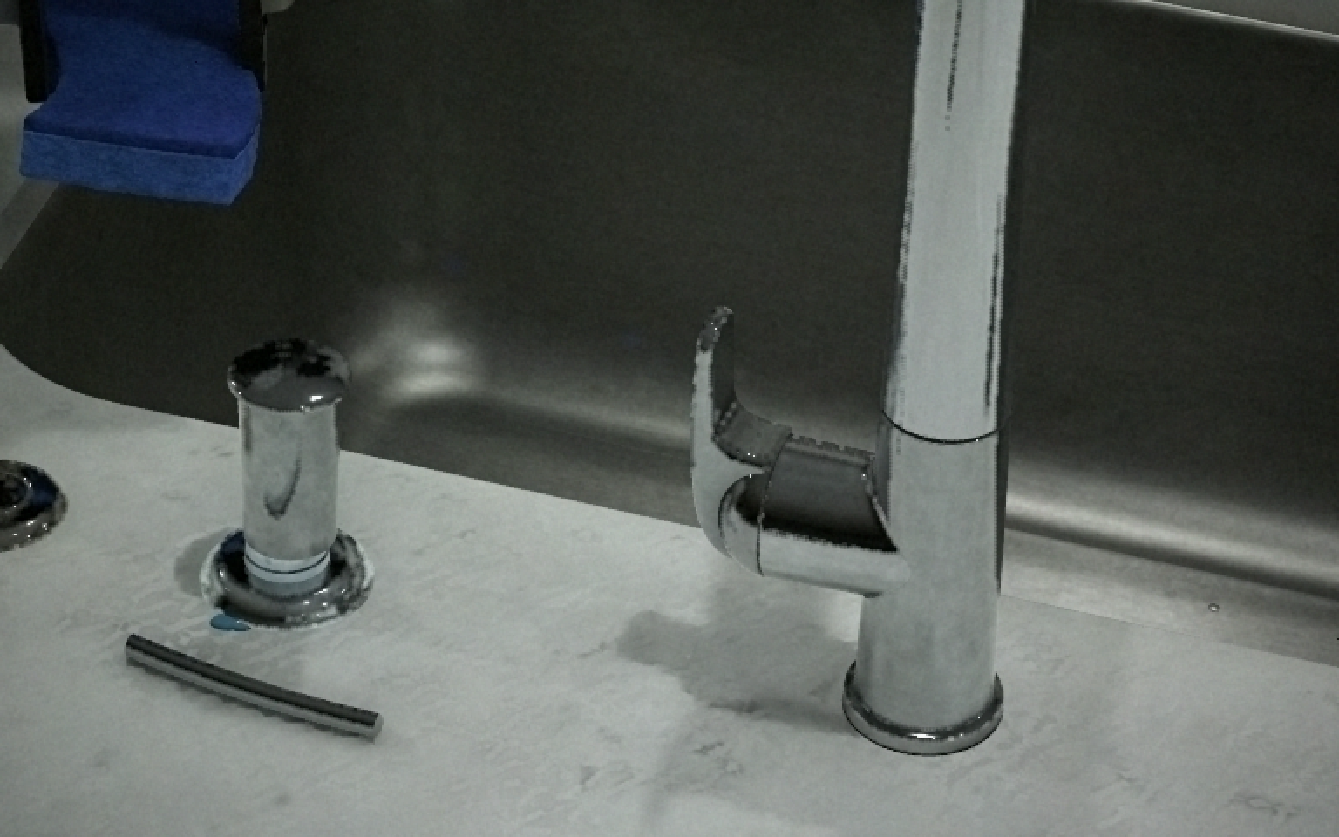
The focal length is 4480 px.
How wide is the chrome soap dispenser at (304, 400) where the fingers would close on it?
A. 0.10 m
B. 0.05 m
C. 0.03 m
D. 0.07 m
C
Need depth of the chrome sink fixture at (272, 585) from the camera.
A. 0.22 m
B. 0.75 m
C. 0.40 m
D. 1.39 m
D
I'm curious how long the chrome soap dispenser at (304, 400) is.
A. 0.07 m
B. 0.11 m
A
